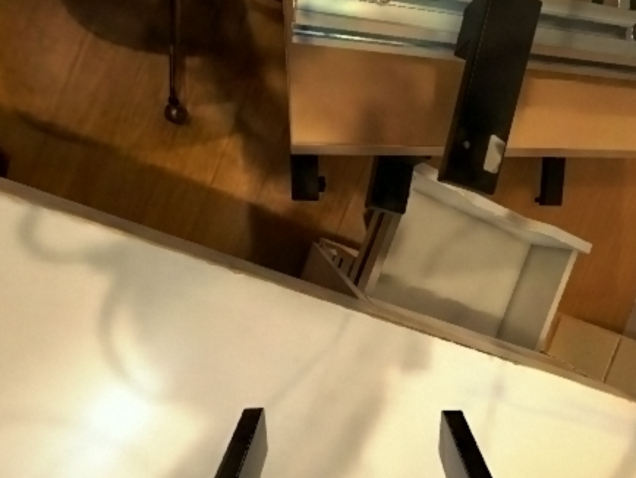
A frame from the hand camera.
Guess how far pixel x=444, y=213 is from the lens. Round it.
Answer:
44 cm
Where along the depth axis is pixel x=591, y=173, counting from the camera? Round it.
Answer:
101 cm
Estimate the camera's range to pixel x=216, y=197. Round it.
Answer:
88 cm
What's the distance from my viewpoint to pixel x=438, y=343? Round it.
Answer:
20 cm
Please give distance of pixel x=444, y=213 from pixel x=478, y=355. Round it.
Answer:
29 cm
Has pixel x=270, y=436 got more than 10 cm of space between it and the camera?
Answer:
yes
